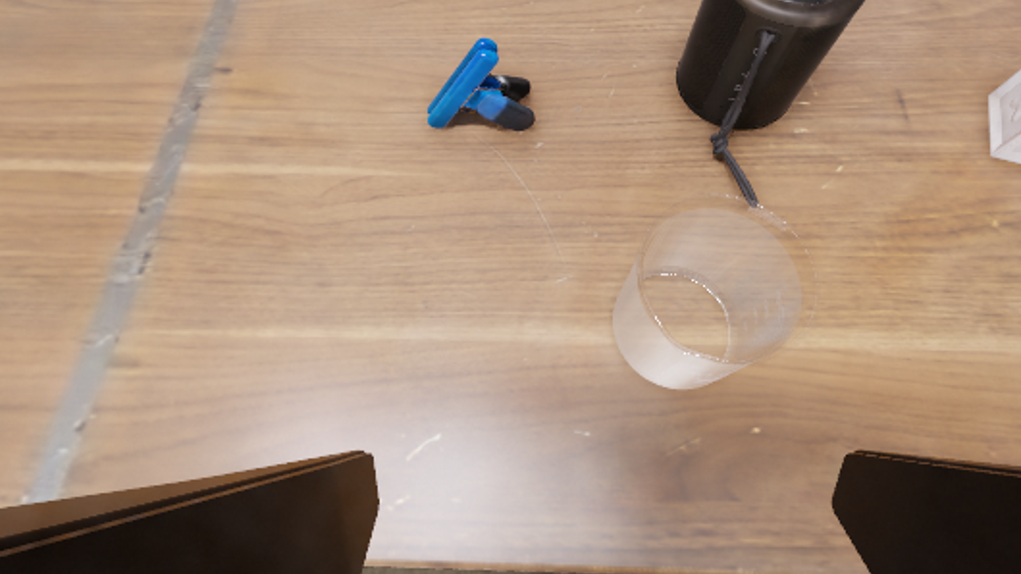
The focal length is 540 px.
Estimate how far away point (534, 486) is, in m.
0.275
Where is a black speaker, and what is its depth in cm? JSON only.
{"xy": [781, 10], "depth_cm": 27.5}
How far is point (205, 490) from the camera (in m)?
0.043
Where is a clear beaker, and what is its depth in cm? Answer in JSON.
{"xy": [715, 253], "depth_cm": 28.4}
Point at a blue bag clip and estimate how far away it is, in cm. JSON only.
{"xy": [492, 95], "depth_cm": 34.0}
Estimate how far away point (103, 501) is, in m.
0.037
